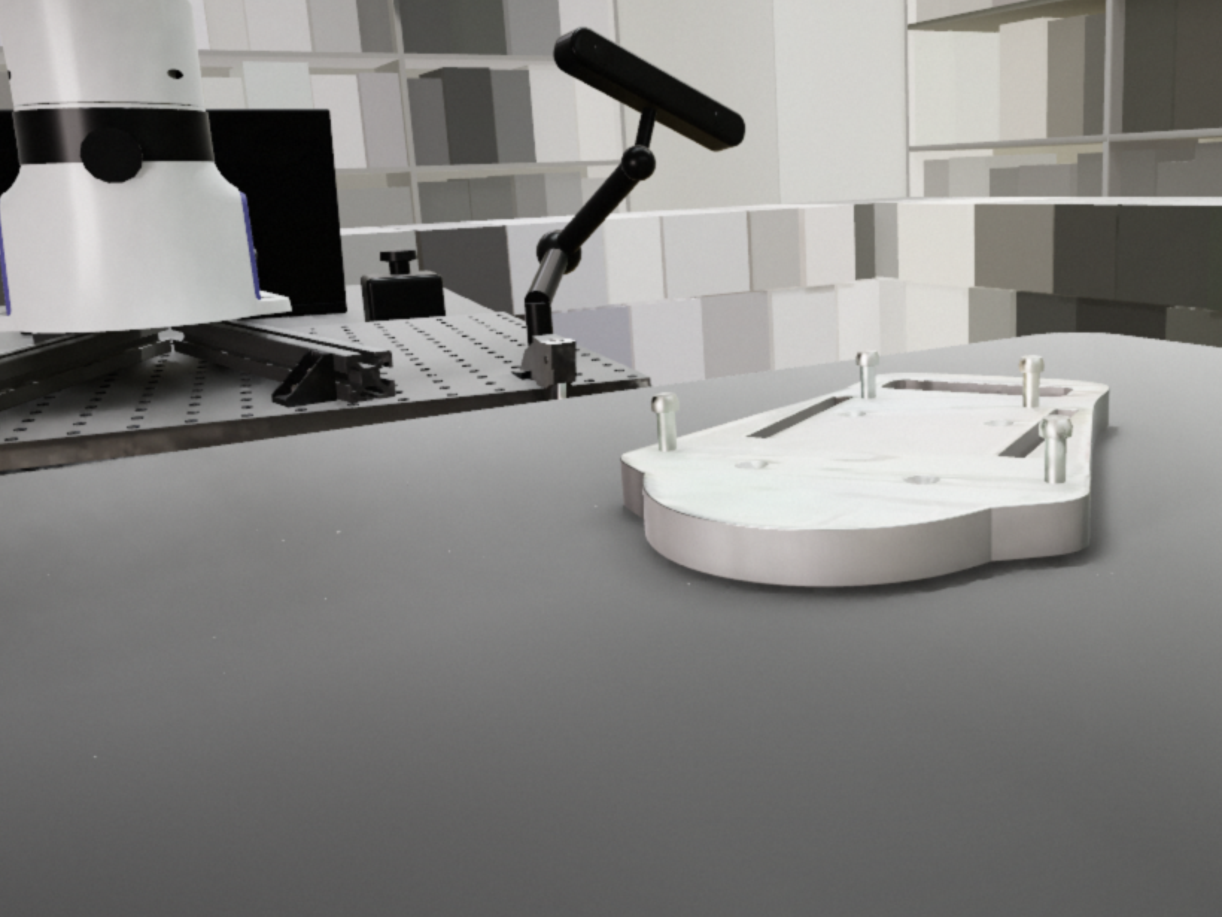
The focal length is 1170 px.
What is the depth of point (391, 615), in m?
0.367
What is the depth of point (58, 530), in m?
0.475
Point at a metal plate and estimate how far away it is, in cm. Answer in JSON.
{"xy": [933, 500], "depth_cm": 39.8}
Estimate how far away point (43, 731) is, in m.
0.296
